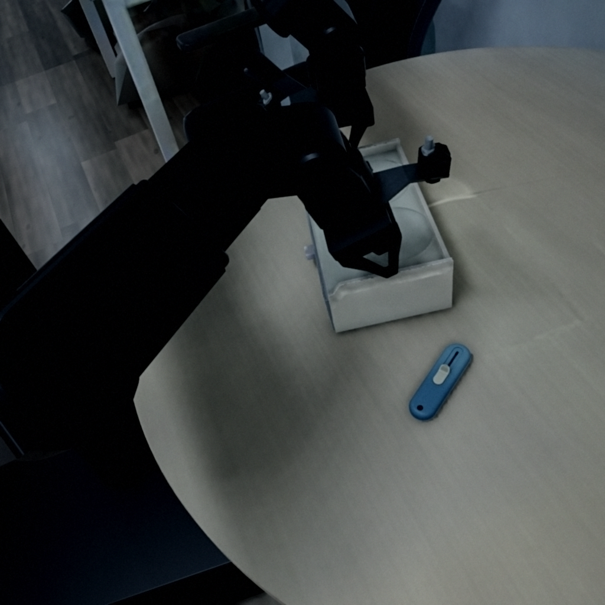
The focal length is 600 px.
**Check whether the surface at (254,20) lies at a greater depth than the blue utility knife at (436,380).
[1] No
[2] Yes**
[2] Yes

**If I'm looking through this camera, how far away is the surface at (424,374)?
[1] 27 inches
[2] 14 inches**
[1] 27 inches

**How far does the camera sit from the surface at (442,103)?
[1] 40 inches
[2] 298 inches
[3] 152 inches
[4] 78 inches**
[1] 40 inches

**Of the surface at (497,491) and the surface at (580,147), which has the smaller depth?
[1] the surface at (580,147)
[2] the surface at (497,491)**
[2] the surface at (497,491)

**What distance separates the blue utility knife at (436,380) from the surface at (254,20)?
[1] 97 inches
[2] 50 inches
[3] 189 inches
[4] 369 inches**
[2] 50 inches

**The surface at (497,491) is how far from the surface at (442,103)?
[1] 6 inches
[2] 13 inches
[3] 26 inches**
[3] 26 inches

**Give the depth of the surface at (392,468) relative to the camera.
[1] 13 inches
[2] 24 inches**
[2] 24 inches

